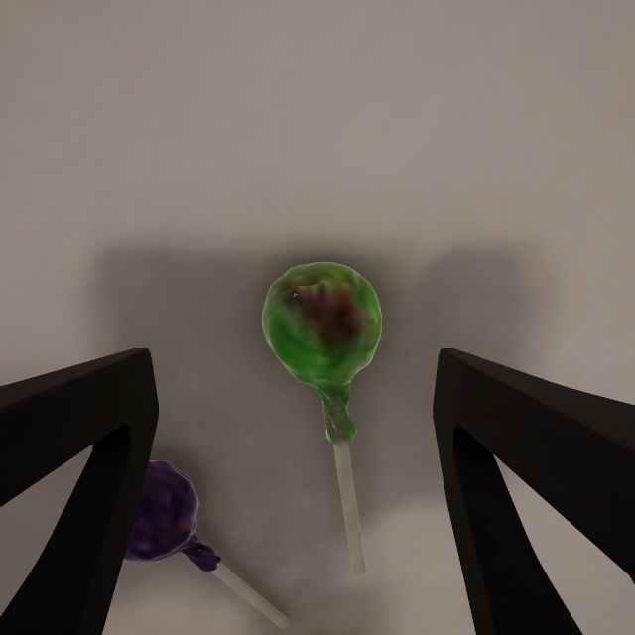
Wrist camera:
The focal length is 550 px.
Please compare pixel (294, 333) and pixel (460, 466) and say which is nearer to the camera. Pixel (460, 466)
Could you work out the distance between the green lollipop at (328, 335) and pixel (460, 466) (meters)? 0.038 metres
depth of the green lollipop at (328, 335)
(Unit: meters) 0.111 metres
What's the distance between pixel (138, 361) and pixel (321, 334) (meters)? 0.037 metres
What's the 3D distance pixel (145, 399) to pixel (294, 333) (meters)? 0.033 metres
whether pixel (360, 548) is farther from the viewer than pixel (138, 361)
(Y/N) Y
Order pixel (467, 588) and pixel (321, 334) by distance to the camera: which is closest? Pixel (467, 588)
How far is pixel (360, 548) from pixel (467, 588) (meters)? 0.065 metres
